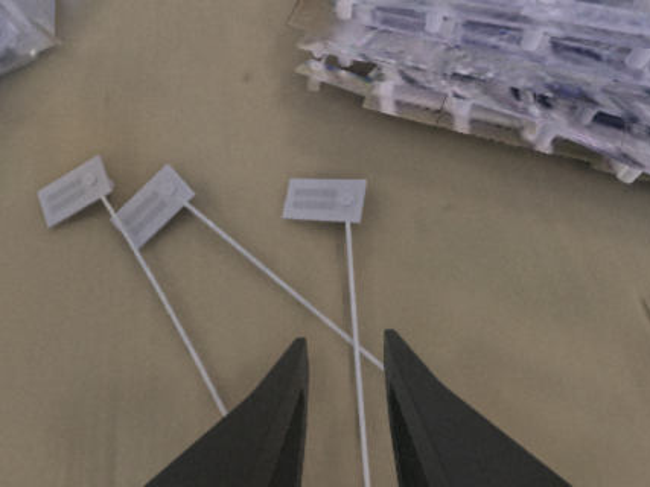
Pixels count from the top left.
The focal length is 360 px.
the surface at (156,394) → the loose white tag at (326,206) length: 11 cm
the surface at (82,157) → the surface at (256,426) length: 19 cm
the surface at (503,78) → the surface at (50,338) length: 23 cm
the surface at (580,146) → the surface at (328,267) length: 13 cm
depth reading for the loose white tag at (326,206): 17 cm
